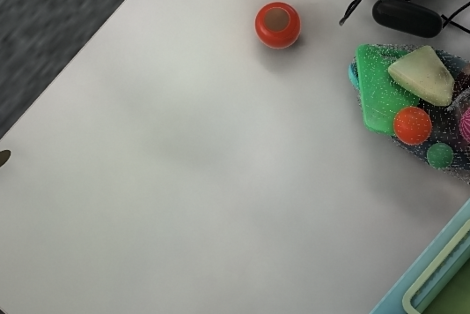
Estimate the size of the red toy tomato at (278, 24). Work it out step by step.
Real span ≈ 5.8 cm
Edge pixels: (278, 1), (278, 48)
Span in the image = 48 - 1 = 47 px
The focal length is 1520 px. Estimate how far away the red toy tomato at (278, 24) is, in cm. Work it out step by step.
Depth = focal length × real span / span in the image = 1520 × 5.8 / 47 = 187.6 cm
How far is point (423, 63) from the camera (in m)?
1.810
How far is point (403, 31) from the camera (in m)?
1.866
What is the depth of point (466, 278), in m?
1.735
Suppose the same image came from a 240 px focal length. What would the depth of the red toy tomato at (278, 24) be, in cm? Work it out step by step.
Depth = focal length × real span / span in the image = 240 × 5.8 / 47 = 29.6 cm
